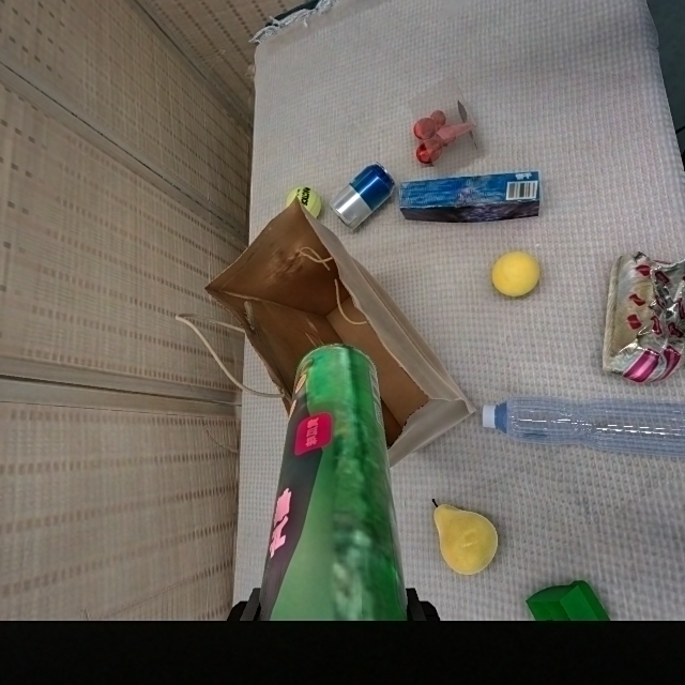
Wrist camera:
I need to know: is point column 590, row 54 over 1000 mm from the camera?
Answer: No
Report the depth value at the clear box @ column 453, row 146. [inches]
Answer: 24.8 in
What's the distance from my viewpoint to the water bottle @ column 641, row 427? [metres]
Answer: 0.465 m
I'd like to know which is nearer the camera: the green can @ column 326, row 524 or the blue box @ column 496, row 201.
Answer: The green can
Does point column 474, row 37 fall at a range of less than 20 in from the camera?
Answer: No
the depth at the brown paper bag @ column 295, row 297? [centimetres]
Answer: 62.5 cm
